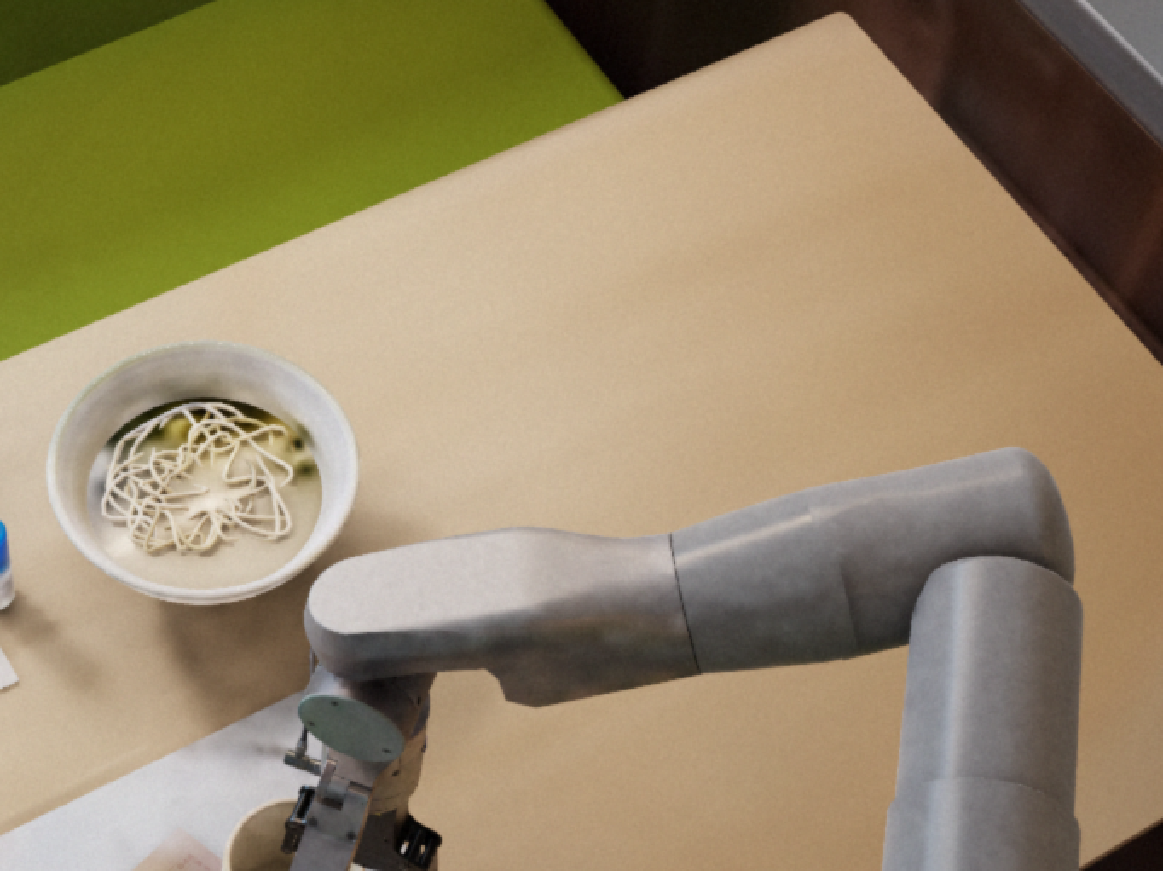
The white bowl located at 275,464 — how wide is it in reality (m)? Reply in plain English.
Maybe 0.2 m.
